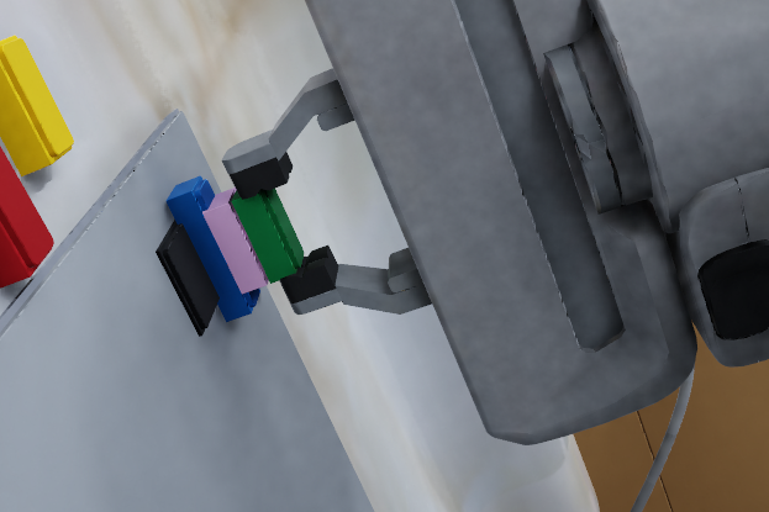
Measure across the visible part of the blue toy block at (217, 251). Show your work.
Real size: about 5.0 cm
Edges: (183, 182), (248, 314)
Size in the image = sqrt((248 - 183)^2 + (314 - 182)^2) = 147 px
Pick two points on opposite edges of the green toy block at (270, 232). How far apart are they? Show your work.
Real size: about 3.0 cm
Edges: (253, 196), (291, 274)
Size in the image = sqrt((291 - 253)^2 + (274 - 196)^2) = 87 px
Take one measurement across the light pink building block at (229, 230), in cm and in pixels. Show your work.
Real size: about 3.5 cm
Edges: (216, 193), (251, 290)
Size in the image = sqrt((251 - 216)^2 + (290 - 193)^2) = 103 px
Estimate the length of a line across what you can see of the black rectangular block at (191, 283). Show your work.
Real size: about 3.2 cm
Edges: (166, 232), (210, 320)
Size in the image = sqrt((210 - 166)^2 + (320 - 232)^2) = 98 px
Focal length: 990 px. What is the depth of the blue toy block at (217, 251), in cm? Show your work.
Depth = focal length * real size / size in the image = 990 * 5.0 / 147 = 33.7 cm
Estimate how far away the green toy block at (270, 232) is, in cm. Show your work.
Depth = focal length * real size / size in the image = 990 * 3.0 / 87 = 34.1 cm
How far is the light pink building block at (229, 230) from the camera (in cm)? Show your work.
Depth = focal length * real size / size in the image = 990 * 3.5 / 103 = 33.6 cm
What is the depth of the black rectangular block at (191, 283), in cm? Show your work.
Depth = focal length * real size / size in the image = 990 * 3.2 / 98 = 32.3 cm
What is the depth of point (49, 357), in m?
0.229
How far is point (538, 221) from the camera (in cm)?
30.7
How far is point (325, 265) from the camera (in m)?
0.329
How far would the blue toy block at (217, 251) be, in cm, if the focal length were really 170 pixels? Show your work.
Depth = focal length * real size / size in the image = 170 * 5.0 / 147 = 5.8 cm
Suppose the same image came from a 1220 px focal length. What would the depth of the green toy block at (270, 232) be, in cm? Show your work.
Depth = focal length * real size / size in the image = 1220 * 3.0 / 87 = 42.1 cm
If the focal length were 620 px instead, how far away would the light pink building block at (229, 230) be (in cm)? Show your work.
Depth = focal length * real size / size in the image = 620 * 3.5 / 103 = 21.1 cm
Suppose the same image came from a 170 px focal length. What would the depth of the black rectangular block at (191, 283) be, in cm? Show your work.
Depth = focal length * real size / size in the image = 170 * 3.2 / 98 = 5.6 cm
